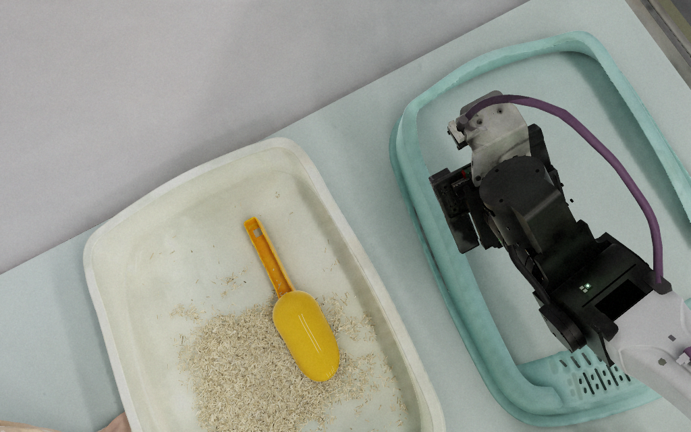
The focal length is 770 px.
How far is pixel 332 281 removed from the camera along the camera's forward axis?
38.99 inches

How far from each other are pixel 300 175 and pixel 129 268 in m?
0.27

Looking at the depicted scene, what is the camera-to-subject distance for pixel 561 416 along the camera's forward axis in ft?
2.93

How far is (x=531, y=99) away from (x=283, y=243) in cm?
48.4

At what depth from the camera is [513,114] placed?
683 mm

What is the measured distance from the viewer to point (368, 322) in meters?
0.96

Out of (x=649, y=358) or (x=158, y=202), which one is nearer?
(x=649, y=358)

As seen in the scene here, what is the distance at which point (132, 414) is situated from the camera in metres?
0.89

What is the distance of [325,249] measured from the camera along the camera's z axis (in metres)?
1.00

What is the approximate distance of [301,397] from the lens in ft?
3.11

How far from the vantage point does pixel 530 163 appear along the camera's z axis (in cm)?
62.6

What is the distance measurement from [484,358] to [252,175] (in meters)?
0.39

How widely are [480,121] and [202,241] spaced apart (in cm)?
48.6

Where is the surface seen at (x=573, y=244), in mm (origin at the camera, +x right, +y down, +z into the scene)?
(184, 23, 621)

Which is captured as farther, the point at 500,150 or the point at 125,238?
the point at 125,238

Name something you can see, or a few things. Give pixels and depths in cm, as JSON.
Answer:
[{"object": "yellow litter scoop", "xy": [320, 354], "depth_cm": 93.7}]

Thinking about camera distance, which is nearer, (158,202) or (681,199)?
(681,199)

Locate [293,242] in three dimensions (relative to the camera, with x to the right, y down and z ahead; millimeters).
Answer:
(-68, 35, 1016)
